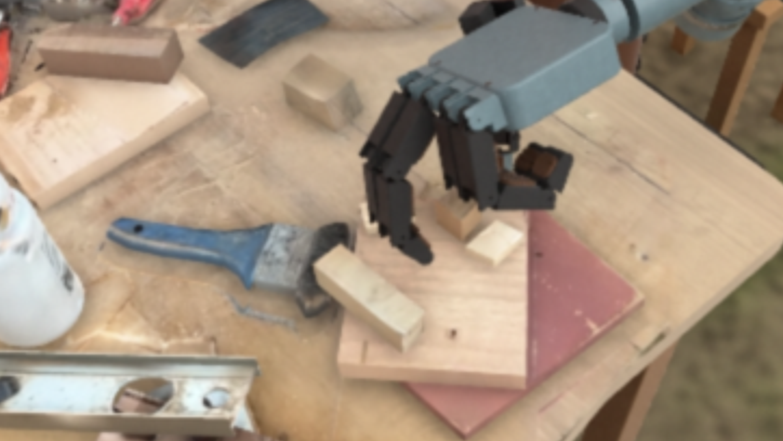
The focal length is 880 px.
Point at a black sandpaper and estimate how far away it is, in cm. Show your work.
Position in the image: (223, 39)
Endpoints: (216, 55), (310, 2)
Apparent span = √((310 - 216)² + (55 - 2)²) = 108 px
Real span ≈ 11.1 cm
Distance from the camera = focal length × real span / apparent span = 880 × 11.1 / 108 = 90.4 cm
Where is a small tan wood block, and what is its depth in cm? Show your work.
Position in the image: (338, 96)
Endpoints: (287, 71), (358, 114)
Apparent span = √((358 - 287)² + (114 - 71)²) = 83 px
Real span ≈ 7.3 cm
Distance from the camera = focal length × real span / apparent span = 880 × 7.3 / 83 = 77.4 cm
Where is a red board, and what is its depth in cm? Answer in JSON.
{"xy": [559, 297], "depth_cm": 67.0}
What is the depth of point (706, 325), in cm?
150.5
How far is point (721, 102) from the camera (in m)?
1.470
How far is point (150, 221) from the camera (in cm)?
72.4
